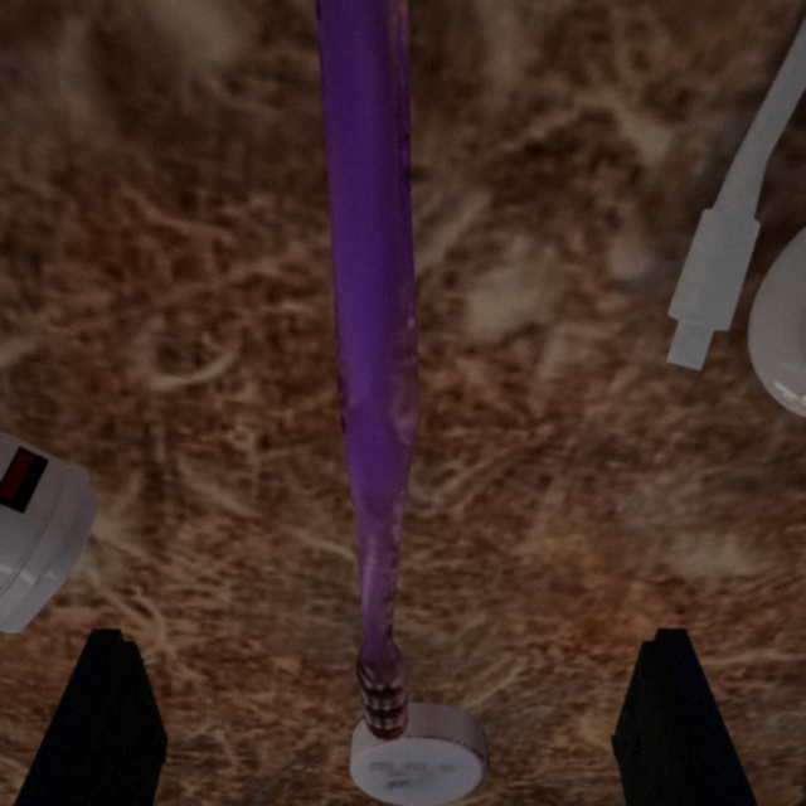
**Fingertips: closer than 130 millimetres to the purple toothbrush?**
yes

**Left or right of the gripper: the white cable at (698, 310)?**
right

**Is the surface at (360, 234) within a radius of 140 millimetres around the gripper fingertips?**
yes

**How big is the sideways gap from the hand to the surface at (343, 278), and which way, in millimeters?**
left 8 millimetres

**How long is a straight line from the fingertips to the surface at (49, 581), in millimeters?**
72 millimetres

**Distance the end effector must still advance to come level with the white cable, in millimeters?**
39 millimetres

